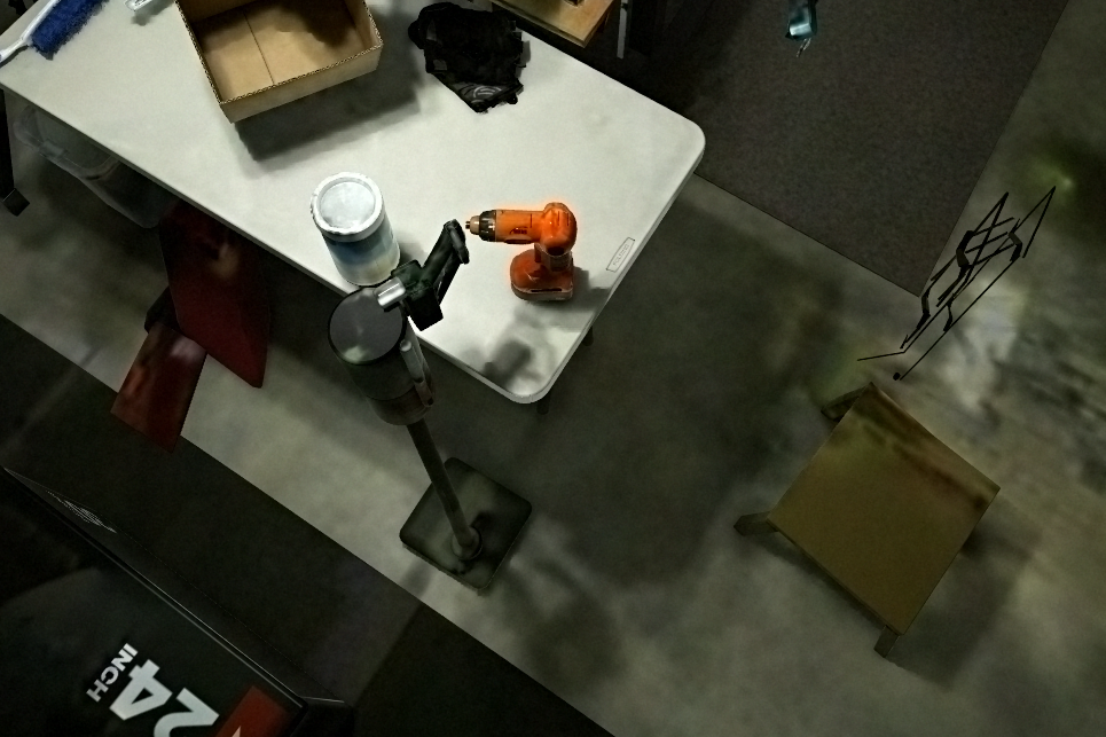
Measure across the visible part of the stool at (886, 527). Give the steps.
Actual size ~ 35.4 cm
Opposite edges: (808, 462), (943, 574)
Size in pixels = sqrt((943 - 808)**2 + (574 - 462)**2) = 175 px
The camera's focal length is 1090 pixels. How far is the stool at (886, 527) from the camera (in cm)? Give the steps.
Depth = focal length * actual size / size in pixels = 1090 * 35.4 / 175 = 220.5 cm
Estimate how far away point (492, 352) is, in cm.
180.4
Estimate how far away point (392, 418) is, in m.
1.768
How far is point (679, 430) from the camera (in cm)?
264.5
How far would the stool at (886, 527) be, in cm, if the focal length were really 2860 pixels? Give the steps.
Depth = focal length * actual size / size in pixels = 2860 * 35.4 / 175 = 578.5 cm
